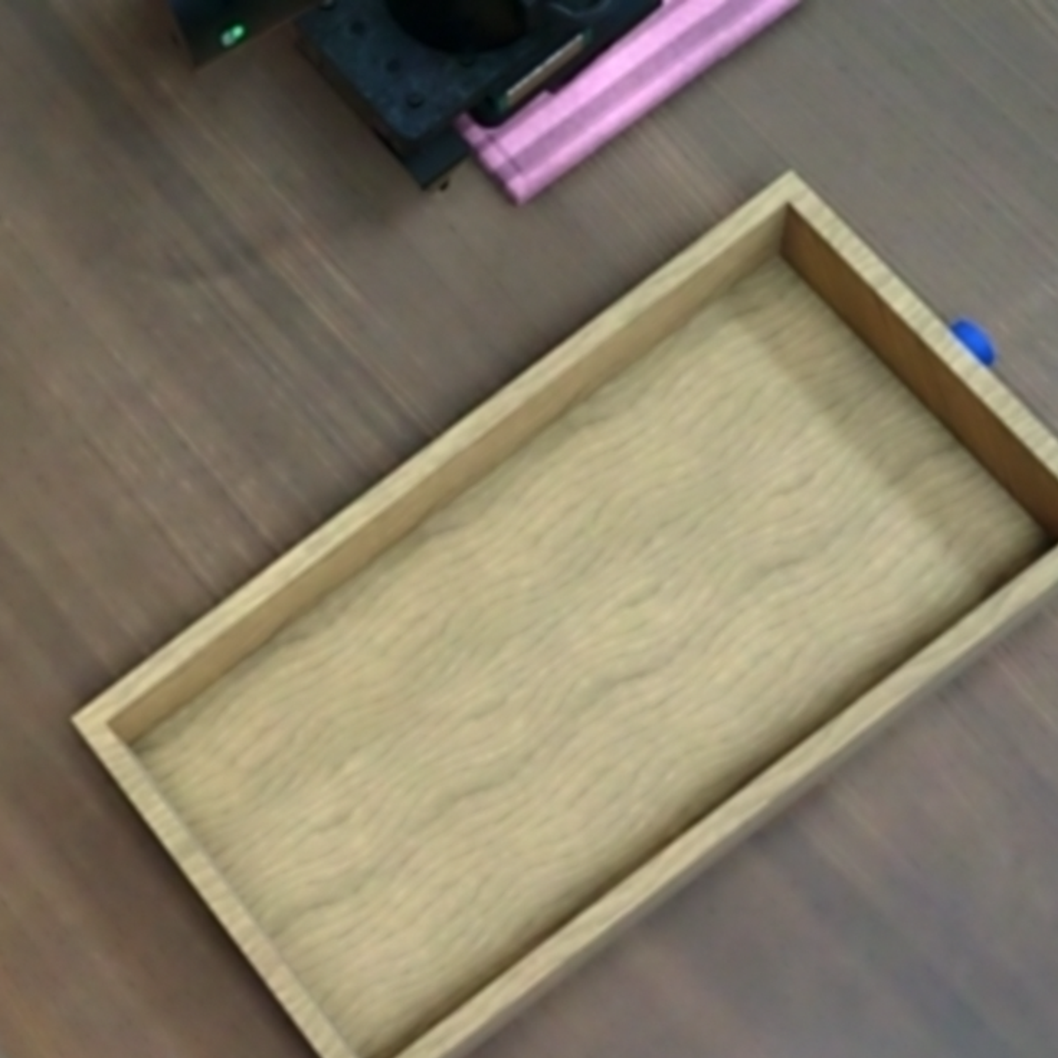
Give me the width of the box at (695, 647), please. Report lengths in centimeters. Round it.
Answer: 16cm
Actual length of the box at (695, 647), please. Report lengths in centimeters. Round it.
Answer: 31cm
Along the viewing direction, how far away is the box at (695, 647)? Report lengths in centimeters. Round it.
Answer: 68cm
